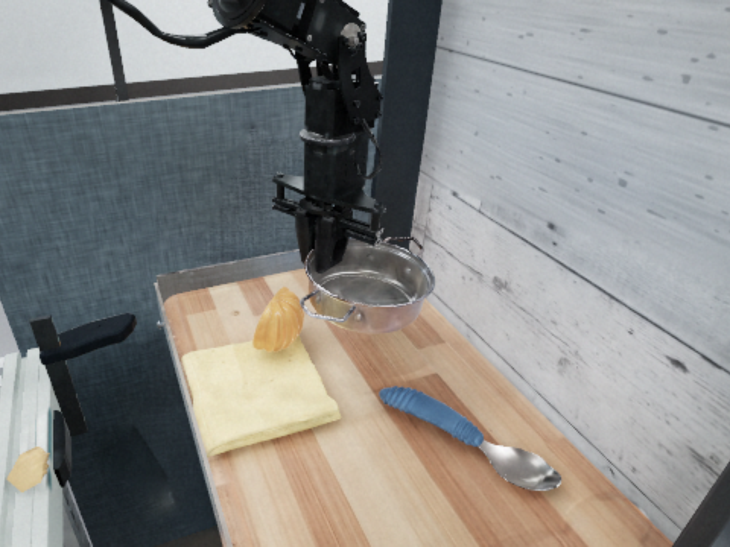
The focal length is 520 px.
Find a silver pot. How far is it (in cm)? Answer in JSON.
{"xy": [358, 283], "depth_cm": 42.7}
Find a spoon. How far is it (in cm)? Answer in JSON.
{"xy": [426, 409], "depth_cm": 37.3}
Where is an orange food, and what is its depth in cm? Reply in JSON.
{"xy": [274, 330], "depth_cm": 41.4}
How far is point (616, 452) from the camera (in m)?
0.331
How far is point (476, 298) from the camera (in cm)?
43.8
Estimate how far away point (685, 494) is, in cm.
29.2
